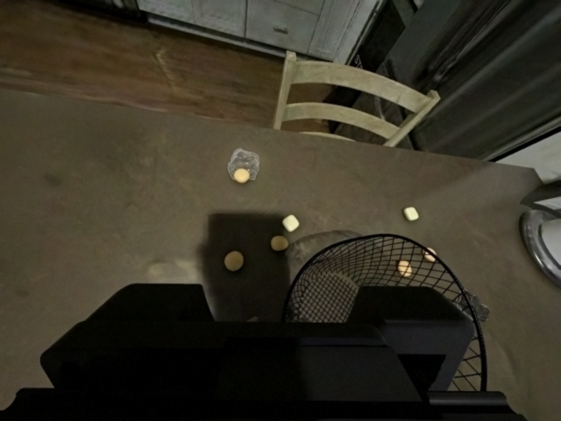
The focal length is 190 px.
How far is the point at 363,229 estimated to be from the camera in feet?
1.053

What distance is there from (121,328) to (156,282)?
233 mm

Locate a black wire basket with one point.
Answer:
(484, 385)

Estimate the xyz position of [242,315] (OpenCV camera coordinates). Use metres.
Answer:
(-0.047, 0.130, 0.232)

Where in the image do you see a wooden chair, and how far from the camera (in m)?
[311, 74], 0.463 m

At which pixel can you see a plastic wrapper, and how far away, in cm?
(245, 163), 30.4 cm

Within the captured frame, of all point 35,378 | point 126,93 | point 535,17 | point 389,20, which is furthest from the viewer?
point 126,93

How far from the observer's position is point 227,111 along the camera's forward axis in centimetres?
152.6

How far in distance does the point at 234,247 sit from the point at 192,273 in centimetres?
6.0

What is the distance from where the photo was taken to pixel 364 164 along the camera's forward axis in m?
0.380

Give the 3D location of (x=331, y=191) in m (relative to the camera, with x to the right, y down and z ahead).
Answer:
(0.091, -0.033, 0.335)

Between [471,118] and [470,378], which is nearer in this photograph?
[470,378]

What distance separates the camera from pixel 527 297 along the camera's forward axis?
13.93 inches

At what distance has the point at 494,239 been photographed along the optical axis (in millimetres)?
391

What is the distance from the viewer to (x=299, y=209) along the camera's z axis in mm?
306

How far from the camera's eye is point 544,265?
38.2 centimetres

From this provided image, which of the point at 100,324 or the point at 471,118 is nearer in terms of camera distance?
the point at 100,324

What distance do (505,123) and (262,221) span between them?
80.9cm

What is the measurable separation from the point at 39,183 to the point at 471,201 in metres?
0.751

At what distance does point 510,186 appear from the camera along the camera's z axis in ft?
1.570
